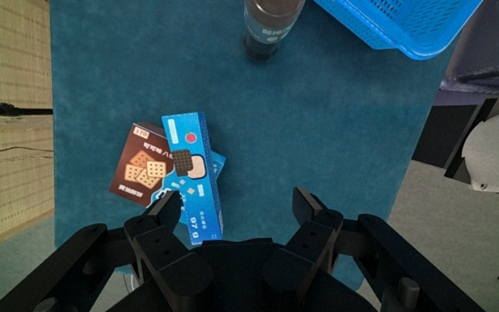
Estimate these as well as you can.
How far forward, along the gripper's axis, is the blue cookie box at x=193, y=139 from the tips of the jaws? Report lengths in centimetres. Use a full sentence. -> The approach depth from the fingertips to the blue cookie box at x=193, y=139 is about 14.4 centimetres.
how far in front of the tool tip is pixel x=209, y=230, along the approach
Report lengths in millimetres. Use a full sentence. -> The approach depth from the fingertips to pixel x=209, y=230 is about 144 millimetres.
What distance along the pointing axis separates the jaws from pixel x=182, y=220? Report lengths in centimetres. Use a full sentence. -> Ignoring sideways offset, pixel x=182, y=220 is ahead of the fingertips along the tool axis by 18.8 centimetres.
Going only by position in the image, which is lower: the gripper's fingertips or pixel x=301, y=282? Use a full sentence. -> In the image, pixel x=301, y=282 appears lower than the gripper's fingertips.
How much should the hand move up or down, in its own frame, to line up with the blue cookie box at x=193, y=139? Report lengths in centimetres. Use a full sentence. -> The TCP, moving up or down in the end effector's frame to center on the blue cookie box at x=193, y=139, needs to go 2.6 centimetres up.
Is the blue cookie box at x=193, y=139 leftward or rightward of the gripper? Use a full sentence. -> Relative to the gripper, the blue cookie box at x=193, y=139 is on the left.
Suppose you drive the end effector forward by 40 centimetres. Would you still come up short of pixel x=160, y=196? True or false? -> False.
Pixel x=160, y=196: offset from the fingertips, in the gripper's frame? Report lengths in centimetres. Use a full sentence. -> In the end effector's own frame, reaching pixel x=160, y=196 takes a move of 13.8 centimetres to the left, 8.3 centimetres down and 18.9 centimetres forward.
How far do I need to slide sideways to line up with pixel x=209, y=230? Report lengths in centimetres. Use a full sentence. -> Laterally, pixel x=209, y=230 lies away from the gripper tips by 4.7 centimetres to the left.
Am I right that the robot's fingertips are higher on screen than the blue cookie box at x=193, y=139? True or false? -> False.
